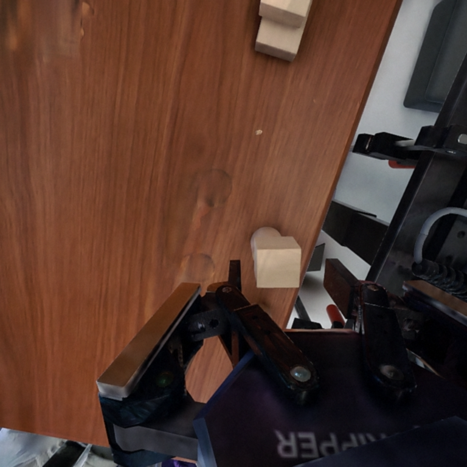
<question>Euclidean distance, fingertips → the surface at (439, 145)? A rough figure will do.</question>
<answer>16 centimeters</answer>
<question>Say whether the arm needs to shift left or right to align with the surface at (110, 345).</question>
<answer>left</answer>
<question>State whether the surface at (124, 195) appears left or right of the gripper.</question>
<answer>left</answer>
<question>In the wrist cam view, is the surface at (110, 345) up or down from where the gripper points, and by how much? A rough figure will do.</question>
<answer>12 centimeters down</answer>
<question>In the tool frame, where vertically is the surface at (124, 195) compared with the gripper's line of pointing? A rough figure will do.</question>
<answer>4 centimeters up</answer>
